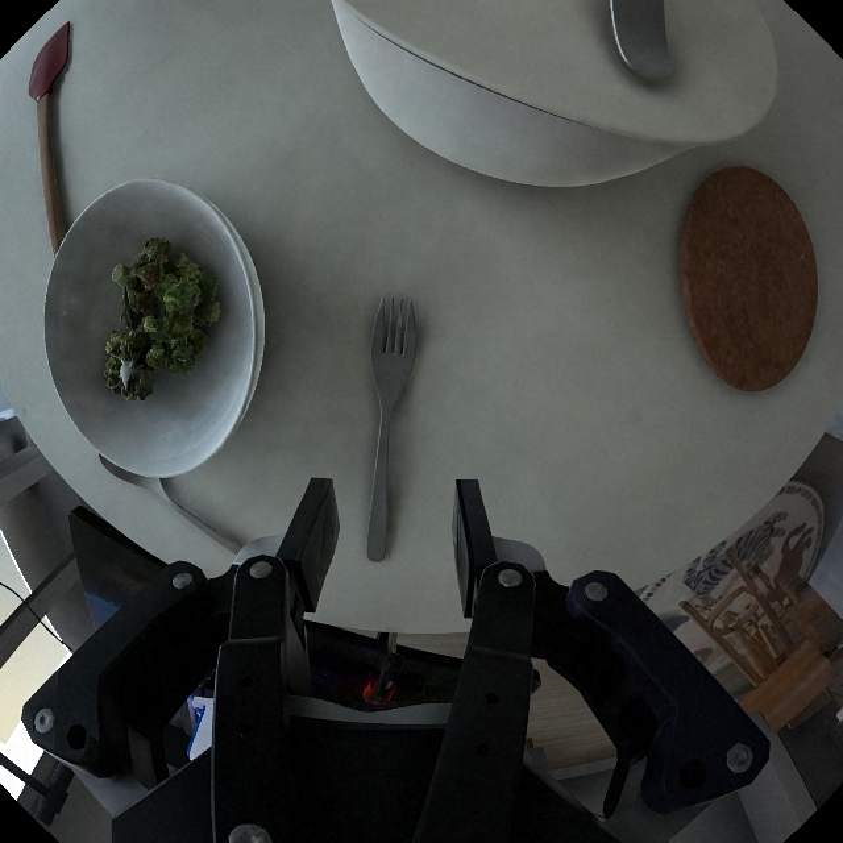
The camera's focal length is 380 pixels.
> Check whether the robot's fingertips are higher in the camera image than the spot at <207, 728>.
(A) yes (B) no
A
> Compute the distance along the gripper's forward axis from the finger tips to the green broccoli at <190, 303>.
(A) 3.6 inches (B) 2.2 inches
A
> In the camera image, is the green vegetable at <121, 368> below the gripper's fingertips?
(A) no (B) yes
A
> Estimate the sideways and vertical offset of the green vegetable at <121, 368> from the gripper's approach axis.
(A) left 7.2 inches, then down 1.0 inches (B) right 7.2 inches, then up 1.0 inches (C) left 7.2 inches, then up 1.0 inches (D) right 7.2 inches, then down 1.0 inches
C
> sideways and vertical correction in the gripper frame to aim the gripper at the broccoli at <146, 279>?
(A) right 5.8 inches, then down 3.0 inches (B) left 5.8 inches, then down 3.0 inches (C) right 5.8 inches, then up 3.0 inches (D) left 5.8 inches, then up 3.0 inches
D
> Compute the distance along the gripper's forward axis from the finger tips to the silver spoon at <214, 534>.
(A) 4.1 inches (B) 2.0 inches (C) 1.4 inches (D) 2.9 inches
A
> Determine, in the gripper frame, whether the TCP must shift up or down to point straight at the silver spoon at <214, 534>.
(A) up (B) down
B
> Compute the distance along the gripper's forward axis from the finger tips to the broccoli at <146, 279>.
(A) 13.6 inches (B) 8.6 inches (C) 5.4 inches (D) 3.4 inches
D
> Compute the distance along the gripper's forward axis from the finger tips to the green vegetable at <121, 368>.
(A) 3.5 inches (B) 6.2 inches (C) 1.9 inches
A
